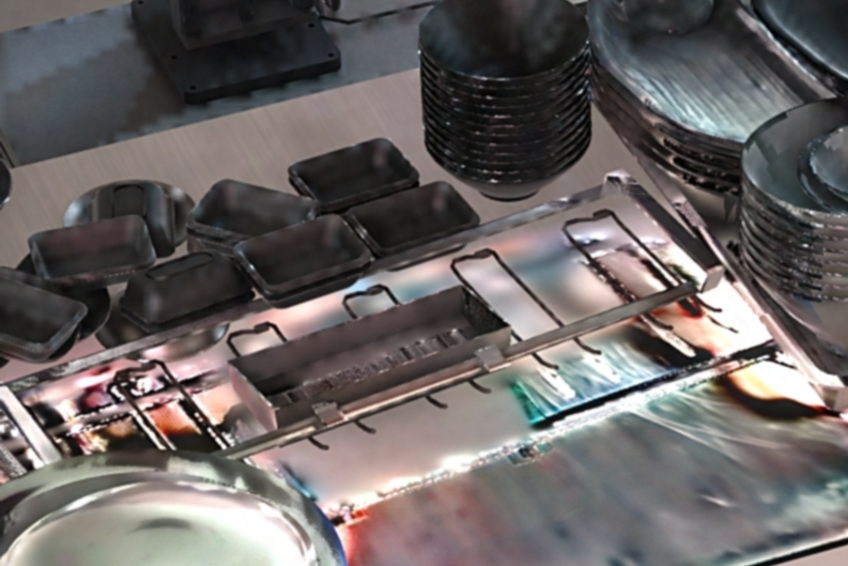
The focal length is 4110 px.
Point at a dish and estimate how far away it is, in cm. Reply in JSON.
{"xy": [360, 169], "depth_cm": 333.9}
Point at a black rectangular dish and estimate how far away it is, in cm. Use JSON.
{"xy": [188, 289], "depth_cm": 314.5}
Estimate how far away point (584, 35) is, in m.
3.257
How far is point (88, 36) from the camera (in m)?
4.242
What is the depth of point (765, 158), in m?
3.131
